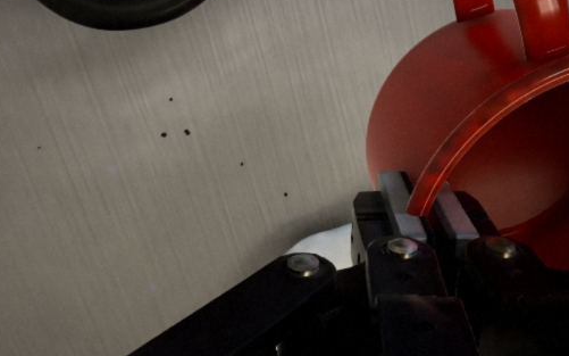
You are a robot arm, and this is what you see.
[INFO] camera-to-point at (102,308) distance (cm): 38.9
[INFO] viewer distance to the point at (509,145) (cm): 22.2
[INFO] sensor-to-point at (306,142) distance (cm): 36.0
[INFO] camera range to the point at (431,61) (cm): 18.5
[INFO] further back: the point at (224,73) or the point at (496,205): point at (224,73)
